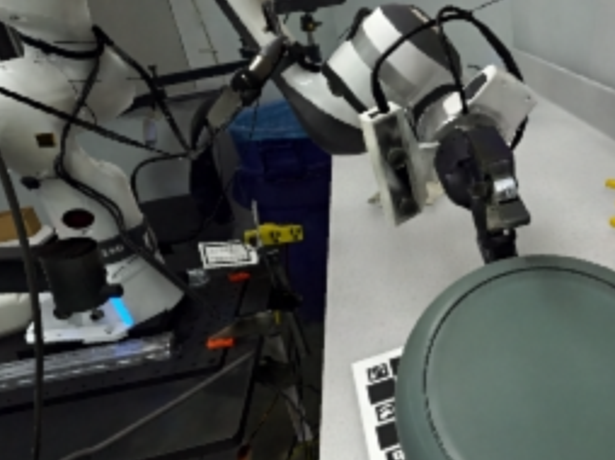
how far away is the plate at pixel (577, 432) from point (560, 95)
Use centimeters. 122.6 cm
What's the distance to the plate at pixel (577, 432) from the camera position, in centimeters? 34.8 cm
Depth of point (521, 349) from the viewer, in centimeters? 39.4 cm
Point (560, 95) farther than point (272, 54) by, in centimeters? 95.1 cm
Say the depth of point (223, 386). Use centimeters. 78.1 cm
